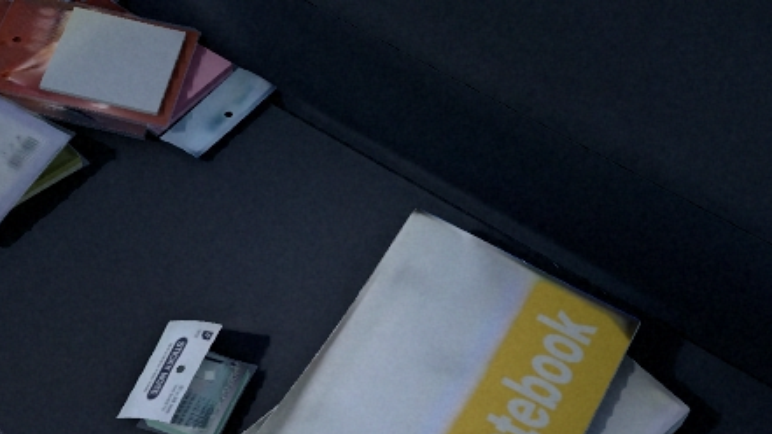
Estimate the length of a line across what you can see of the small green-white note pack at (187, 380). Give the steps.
True size: about 5.6 cm
Endpoints: (149, 360), (235, 405)
Size in the image = sqrt((235 - 149)^2 + (405 - 360)^2) = 97 px
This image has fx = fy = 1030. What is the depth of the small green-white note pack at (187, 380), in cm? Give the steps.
Depth = focal length * true size / size in the image = 1030 * 5.6 / 97 = 59.5 cm
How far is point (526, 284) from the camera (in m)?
0.587
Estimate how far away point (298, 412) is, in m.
0.539
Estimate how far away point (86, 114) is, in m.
0.678
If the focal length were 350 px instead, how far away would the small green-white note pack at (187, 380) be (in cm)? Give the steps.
Depth = focal length * true size / size in the image = 350 * 5.6 / 97 = 20.2 cm
